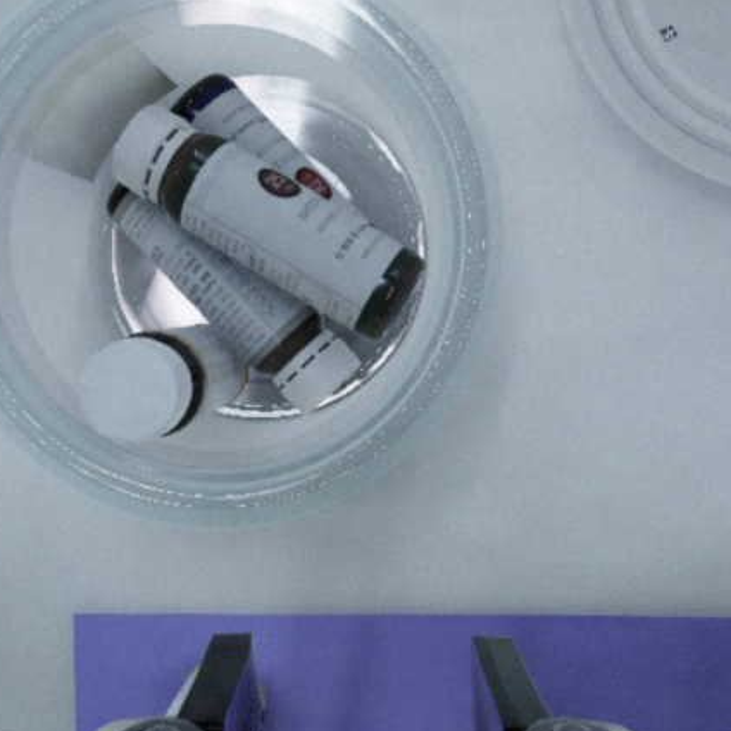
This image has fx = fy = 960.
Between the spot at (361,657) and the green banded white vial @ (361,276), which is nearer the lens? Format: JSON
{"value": "green banded white vial @ (361,276)"}
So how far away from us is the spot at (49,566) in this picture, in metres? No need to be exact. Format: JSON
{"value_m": 0.28}
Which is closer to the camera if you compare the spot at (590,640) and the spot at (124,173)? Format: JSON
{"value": "spot at (124,173)"}
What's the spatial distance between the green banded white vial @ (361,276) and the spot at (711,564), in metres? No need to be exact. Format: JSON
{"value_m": 0.14}
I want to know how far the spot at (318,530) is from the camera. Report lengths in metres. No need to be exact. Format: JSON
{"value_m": 0.28}
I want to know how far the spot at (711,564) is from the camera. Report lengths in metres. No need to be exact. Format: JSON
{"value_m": 0.27}
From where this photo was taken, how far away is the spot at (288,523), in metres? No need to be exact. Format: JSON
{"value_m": 0.28}
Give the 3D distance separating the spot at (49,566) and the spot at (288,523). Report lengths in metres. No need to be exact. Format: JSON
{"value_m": 0.07}
